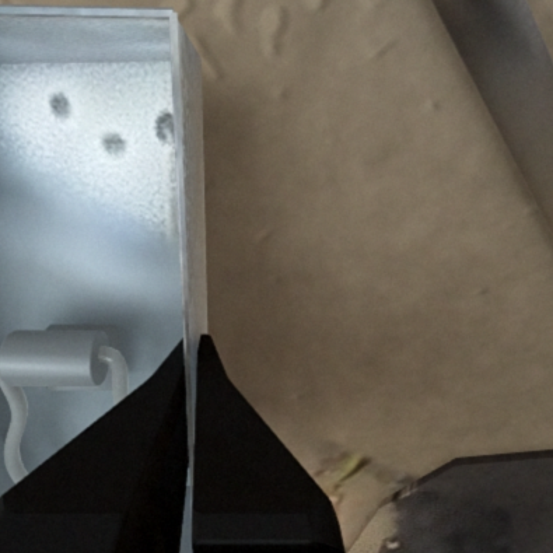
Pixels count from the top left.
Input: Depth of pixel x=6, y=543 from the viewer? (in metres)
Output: 0.038 m
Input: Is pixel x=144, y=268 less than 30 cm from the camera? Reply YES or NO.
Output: YES
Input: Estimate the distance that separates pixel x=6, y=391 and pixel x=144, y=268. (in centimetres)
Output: 6.4 cm
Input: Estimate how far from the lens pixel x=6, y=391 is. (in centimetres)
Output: 11.1 cm
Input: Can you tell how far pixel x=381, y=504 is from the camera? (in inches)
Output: 9.2 in
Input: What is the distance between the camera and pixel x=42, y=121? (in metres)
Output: 0.108 m
